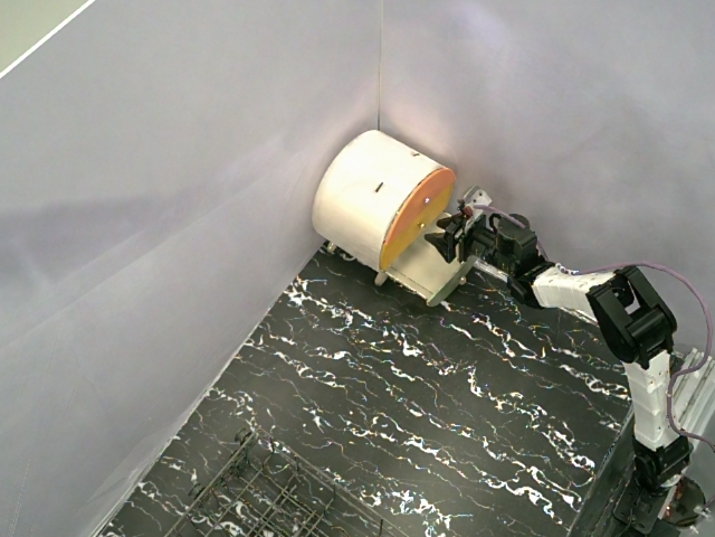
Operator: depth of the spot at (266,320)
Round it. Use a full sentence.
Robot: The camera sees the spot at (266,320) at a depth of 1.8 metres.
Operator: Range to the dark wire dish rack seen at (202,493)? Round it. Use a full sentence.
Robot: The estimated depth of the dark wire dish rack seen at (202,493) from the camera is 1.5 metres.
Operator: Tell me the distance from the viewpoint to the spot at (601,474). Round it. Use a full sentence.
Robot: The photo places the spot at (601,474) at a depth of 1.6 metres.
Operator: What is the distance between the dark wire dish rack seen at (202,493) and the spot at (601,474), measured point to point? Round it. Use a full sentence.
Robot: The distance from the dark wire dish rack seen at (202,493) to the spot at (601,474) is 0.7 metres.
Operator: How much distance separates the camera from the spot at (269,358)? Round it. Use a full sentence.
Robot: In this image, the depth of the spot at (269,358) is roughly 1.8 metres.
